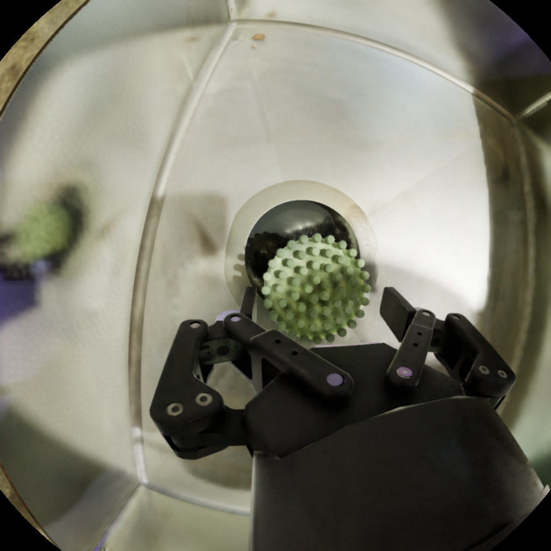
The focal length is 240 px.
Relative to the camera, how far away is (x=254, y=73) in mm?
168

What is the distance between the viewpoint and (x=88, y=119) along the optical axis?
0.073m

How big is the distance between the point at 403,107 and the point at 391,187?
9.4cm

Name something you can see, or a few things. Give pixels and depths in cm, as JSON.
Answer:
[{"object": "green scrubber", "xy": [302, 282], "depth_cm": 13.9}]

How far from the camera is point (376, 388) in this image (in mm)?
70

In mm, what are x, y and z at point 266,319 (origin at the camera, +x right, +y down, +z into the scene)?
(-6, 31, 168)

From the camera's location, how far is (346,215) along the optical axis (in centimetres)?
16.9

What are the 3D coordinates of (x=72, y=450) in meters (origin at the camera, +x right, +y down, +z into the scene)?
(-0.123, 0.106, 0.080)

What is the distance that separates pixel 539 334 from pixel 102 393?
397mm

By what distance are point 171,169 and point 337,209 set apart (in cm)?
13.3

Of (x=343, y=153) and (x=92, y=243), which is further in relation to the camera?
(x=343, y=153)

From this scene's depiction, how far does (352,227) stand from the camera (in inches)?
6.65

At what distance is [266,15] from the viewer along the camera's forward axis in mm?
152

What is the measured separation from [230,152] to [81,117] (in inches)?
4.58

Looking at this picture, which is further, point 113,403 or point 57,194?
point 113,403

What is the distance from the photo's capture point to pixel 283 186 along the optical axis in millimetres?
169

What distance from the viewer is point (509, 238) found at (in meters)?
0.165

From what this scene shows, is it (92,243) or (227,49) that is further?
(227,49)
